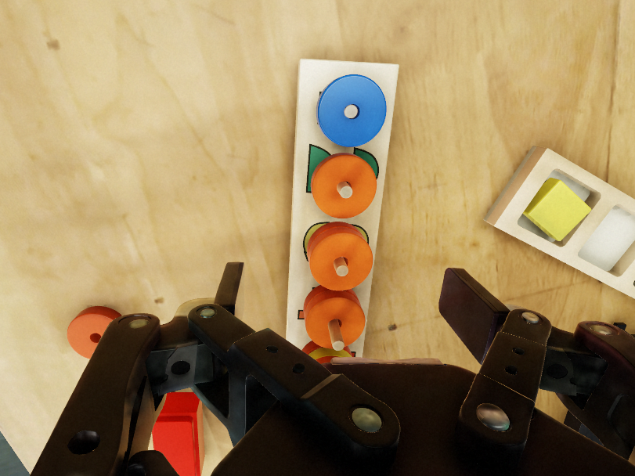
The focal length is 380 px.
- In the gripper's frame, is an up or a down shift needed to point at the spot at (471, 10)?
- Up.
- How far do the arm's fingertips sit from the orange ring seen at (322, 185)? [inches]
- Approx. 2.2 inches.
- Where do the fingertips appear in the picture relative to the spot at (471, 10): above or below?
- Below.
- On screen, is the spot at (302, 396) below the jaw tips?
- Yes.
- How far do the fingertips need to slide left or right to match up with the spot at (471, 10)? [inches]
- Right by 3.2 inches.
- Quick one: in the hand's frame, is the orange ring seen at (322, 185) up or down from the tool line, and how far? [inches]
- Up by 1.1 inches.
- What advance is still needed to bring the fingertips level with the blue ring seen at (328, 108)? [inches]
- Approx. 1.9 inches.
